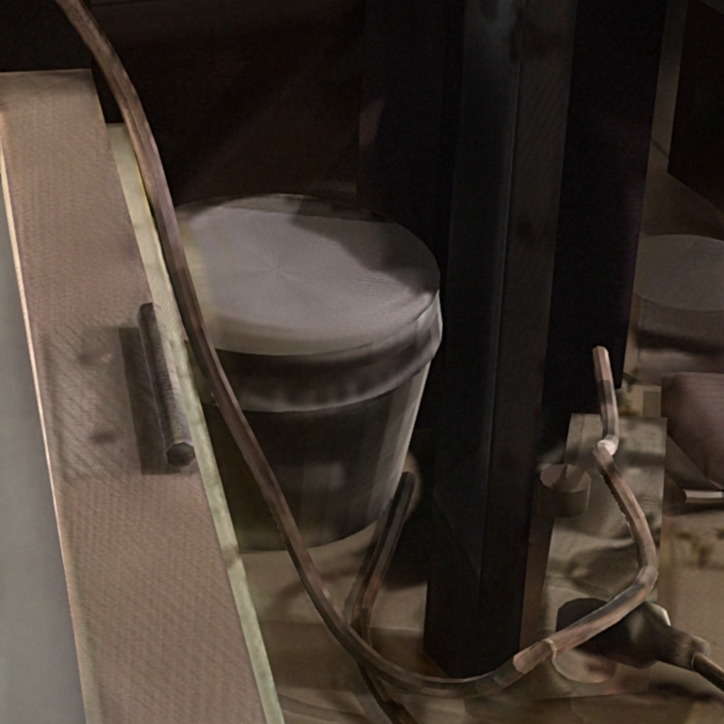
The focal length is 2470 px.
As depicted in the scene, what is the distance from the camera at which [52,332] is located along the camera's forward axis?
79.2 cm

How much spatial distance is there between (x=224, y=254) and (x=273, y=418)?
0.329ft

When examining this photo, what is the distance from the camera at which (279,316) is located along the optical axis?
3.702 feet

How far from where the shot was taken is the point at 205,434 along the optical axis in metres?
0.804

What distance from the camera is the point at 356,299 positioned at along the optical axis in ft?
3.756

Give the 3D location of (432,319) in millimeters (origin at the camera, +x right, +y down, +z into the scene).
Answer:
(33, -20, 1152)

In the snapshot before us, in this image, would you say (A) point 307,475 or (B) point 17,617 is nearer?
(B) point 17,617

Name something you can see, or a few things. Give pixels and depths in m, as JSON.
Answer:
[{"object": "power cords", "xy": [386, 538], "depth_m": 1.168}]

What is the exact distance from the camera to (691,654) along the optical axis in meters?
1.023

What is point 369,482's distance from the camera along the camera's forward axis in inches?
46.02

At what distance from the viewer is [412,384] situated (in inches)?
45.36

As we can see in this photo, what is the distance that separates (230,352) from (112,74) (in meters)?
0.191

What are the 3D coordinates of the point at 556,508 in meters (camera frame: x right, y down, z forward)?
(0.091, 0.068, 1.152)

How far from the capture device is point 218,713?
63.2cm

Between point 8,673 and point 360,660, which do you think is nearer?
point 8,673

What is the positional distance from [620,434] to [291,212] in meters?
0.195

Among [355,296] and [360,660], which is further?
[355,296]

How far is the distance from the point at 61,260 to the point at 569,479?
39.0 centimetres
